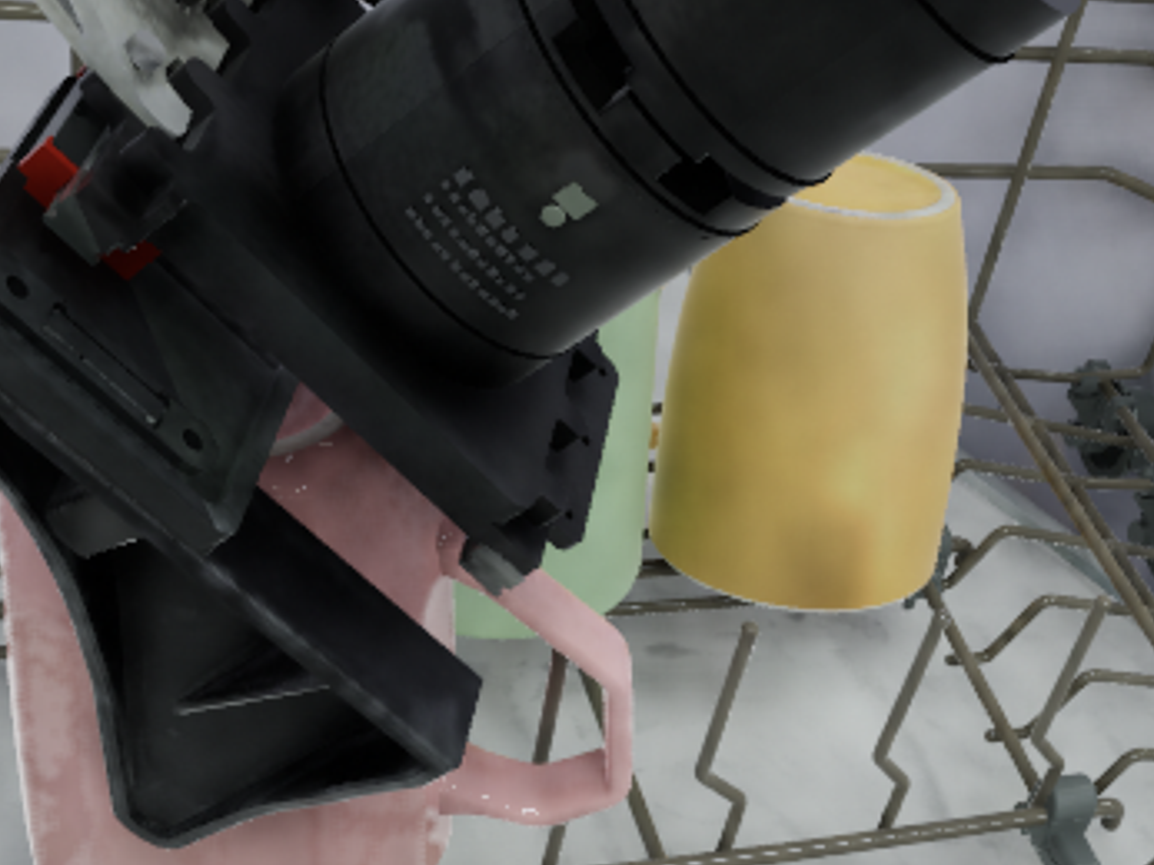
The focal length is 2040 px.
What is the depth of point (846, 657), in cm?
60.3
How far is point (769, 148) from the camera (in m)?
0.276
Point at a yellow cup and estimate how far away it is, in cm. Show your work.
Pixel: (756, 480)
Opposite edges: (672, 355), (960, 403)
Size in pixels = sqrt((960 - 672)^2 + (403 - 355)^2) = 292 px
Physical size ≈ 7.6 cm
Depth = focal length * physical size / size in pixels = 2040 * 7.6 / 292 = 53.1 cm
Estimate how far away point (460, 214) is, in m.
0.284
